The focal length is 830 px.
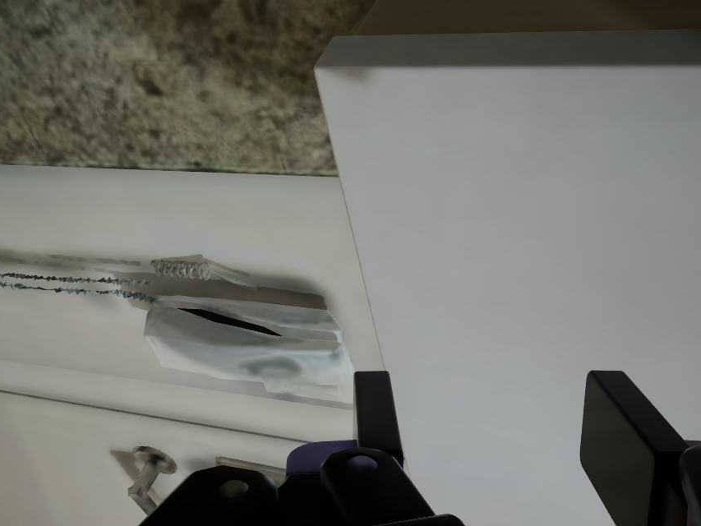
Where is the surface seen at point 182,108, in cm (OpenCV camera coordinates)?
(-13.1, -12.1, 64.6)

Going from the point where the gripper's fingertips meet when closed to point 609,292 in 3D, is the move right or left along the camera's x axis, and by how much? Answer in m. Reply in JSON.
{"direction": "right", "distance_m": 0.049}

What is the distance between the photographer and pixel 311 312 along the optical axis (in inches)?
30.10

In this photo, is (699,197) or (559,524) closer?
(699,197)

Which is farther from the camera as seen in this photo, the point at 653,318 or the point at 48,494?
the point at 48,494

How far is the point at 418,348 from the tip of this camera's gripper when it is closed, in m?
0.119

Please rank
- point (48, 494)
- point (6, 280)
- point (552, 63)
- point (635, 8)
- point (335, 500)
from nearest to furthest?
1. point (335, 500)
2. point (552, 63)
3. point (635, 8)
4. point (6, 280)
5. point (48, 494)

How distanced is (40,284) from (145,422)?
0.235m

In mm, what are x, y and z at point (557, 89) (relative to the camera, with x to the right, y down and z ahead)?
(51, -43, 205)

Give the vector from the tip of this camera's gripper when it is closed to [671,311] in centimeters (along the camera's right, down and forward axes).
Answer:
(6.6, -1.6, 7.1)

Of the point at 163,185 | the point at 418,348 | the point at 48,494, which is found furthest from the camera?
the point at 48,494

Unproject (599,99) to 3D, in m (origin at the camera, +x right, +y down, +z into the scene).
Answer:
(0.061, -0.040, 0.203)

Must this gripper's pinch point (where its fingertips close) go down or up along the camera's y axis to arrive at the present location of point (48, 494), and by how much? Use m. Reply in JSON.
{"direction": "down", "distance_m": 0.337}

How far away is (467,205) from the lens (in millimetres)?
239

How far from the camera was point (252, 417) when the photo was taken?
0.960 metres

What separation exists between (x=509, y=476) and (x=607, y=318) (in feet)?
0.333

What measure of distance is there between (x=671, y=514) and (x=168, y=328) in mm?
692

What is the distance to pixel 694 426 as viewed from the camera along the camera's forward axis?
273 millimetres

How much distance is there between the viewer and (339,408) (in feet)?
2.941

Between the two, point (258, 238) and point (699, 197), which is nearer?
point (699, 197)

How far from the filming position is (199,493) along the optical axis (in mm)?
115

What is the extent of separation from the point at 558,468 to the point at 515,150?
0.476 ft

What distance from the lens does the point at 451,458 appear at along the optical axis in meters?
0.331

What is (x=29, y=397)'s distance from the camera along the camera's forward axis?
109.8 cm

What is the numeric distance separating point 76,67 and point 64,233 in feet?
0.763

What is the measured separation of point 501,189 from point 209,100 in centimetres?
44.0

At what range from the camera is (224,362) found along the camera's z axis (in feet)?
2.507
